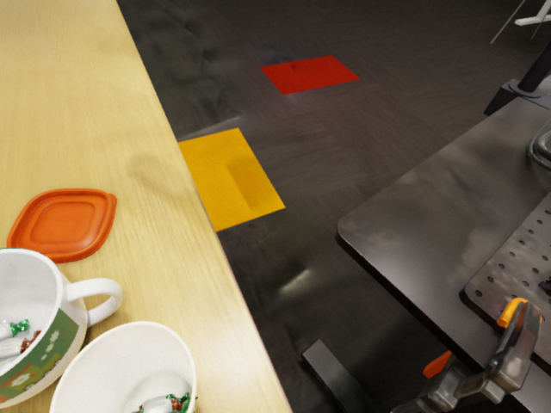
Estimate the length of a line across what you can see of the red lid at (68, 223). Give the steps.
True size ≈ 11.9 cm
Opposite edges: (23, 208), (107, 236)
Size in pixels = sqrt((107 - 23)^2 + (236 - 208)^2) = 89 px
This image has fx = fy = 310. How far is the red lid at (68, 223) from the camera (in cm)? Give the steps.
Depth = focal length * true size / size in pixels = 310 * 11.9 / 89 = 41.4 cm
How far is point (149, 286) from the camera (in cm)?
35.8
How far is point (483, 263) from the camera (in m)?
0.35
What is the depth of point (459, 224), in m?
0.38
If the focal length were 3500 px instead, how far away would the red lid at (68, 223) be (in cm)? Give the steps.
Depth = focal length * true size / size in pixels = 3500 * 11.9 / 89 = 468.0 cm
